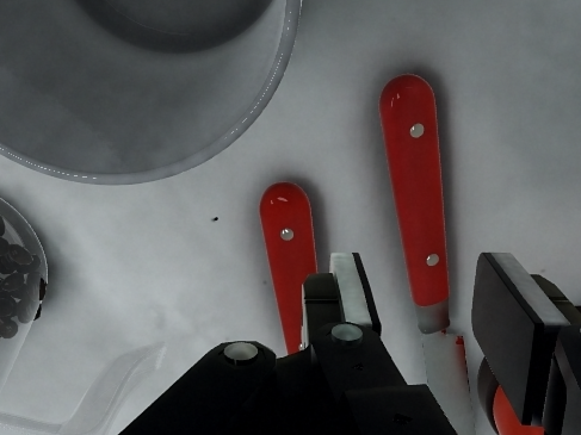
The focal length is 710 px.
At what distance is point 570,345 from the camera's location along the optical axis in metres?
0.123

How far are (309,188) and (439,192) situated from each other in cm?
4.5

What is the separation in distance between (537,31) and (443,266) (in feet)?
0.279

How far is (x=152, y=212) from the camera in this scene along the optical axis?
260 mm

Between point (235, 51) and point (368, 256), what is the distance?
0.329 ft

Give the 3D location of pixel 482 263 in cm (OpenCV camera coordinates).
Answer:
(4.3, 1.0, 16.3)

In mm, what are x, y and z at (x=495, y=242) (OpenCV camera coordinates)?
(74, 9, 261)

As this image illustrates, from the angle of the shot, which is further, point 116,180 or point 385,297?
point 385,297

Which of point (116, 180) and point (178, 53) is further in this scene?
point (178, 53)

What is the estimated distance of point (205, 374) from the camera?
11.3 cm

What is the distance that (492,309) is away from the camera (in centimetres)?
15.6

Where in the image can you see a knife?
(407, 116)

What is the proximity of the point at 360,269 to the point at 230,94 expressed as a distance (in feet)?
0.164

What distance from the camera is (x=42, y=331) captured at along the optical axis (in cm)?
28.9

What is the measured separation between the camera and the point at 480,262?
6.51 inches

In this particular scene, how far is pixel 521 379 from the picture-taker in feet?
0.454

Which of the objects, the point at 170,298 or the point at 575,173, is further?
the point at 170,298

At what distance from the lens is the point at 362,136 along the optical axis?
0.242 meters
